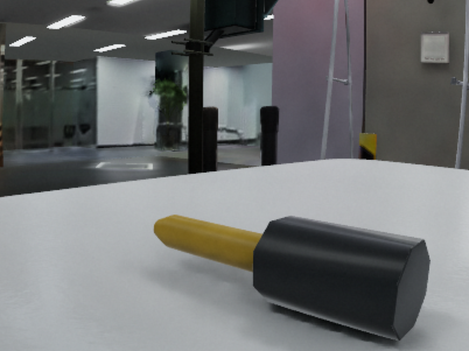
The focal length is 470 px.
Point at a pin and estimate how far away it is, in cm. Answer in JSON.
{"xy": [289, 275], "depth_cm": 7.8}
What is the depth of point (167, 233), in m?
0.104
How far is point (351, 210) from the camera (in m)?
0.177
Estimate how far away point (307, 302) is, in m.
0.076
